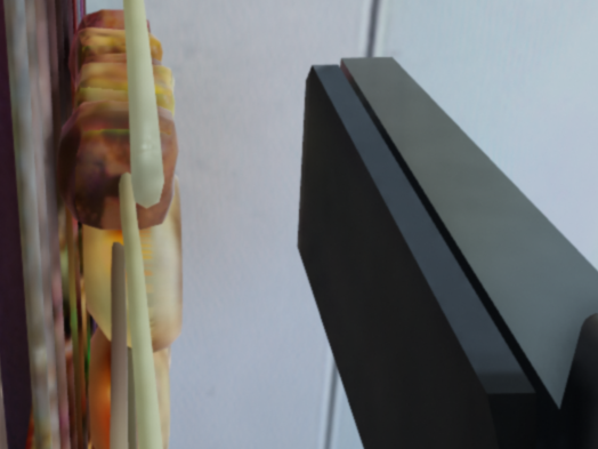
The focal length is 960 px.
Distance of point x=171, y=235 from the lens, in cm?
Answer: Approximately 20 cm
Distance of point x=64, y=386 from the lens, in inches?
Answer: Approximately 7 in
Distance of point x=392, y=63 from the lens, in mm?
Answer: Approximately 77 mm
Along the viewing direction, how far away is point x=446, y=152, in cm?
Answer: Approximately 6 cm
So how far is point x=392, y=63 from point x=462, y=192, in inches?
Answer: Approximately 1 in
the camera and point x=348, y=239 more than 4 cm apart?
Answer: Yep
